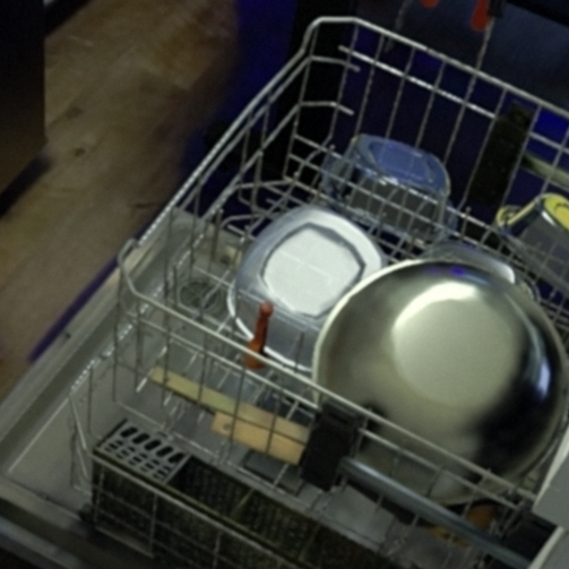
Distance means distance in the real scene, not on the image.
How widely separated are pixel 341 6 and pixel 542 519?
965 millimetres

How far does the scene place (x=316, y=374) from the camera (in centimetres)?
120.9

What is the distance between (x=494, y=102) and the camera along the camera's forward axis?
2.441 m

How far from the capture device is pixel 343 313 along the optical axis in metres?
1.204

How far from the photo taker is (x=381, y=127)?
2341 mm

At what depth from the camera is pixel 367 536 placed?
1.567m

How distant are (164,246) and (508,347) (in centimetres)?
78.5

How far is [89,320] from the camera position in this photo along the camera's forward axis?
5.585ft

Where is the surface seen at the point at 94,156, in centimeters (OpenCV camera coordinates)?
(-34.6, -23.3, 217.5)

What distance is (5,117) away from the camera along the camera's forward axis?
1880 mm

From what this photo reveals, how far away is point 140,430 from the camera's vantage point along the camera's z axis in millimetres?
1401

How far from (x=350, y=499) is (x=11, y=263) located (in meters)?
0.751

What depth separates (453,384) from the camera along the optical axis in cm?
112.7

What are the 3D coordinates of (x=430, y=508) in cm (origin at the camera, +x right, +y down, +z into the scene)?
(13.9, 21.3, 110.0)

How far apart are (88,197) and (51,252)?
143 millimetres

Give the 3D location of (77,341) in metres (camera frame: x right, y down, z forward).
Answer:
(-0.291, 0.080, 1.678)

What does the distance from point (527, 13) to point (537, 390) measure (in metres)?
1.707
